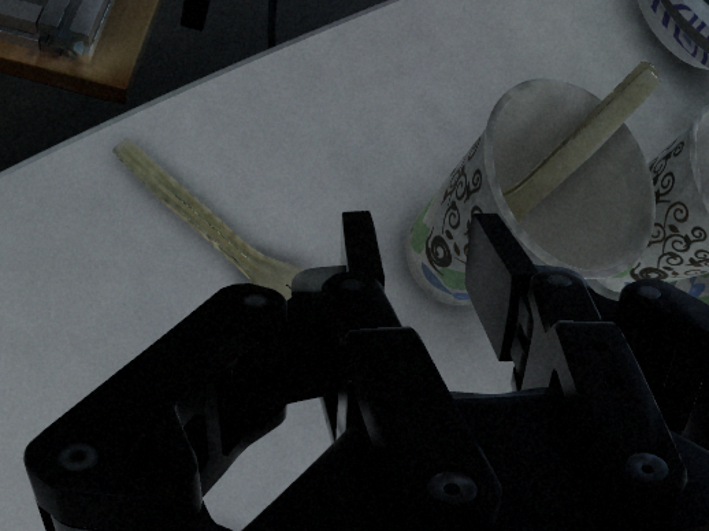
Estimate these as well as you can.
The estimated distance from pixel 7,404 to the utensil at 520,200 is two hundred fifty-eight millimetres.
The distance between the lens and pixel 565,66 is four hundred thirty-eight millimetres.
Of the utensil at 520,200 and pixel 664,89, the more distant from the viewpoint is pixel 664,89.
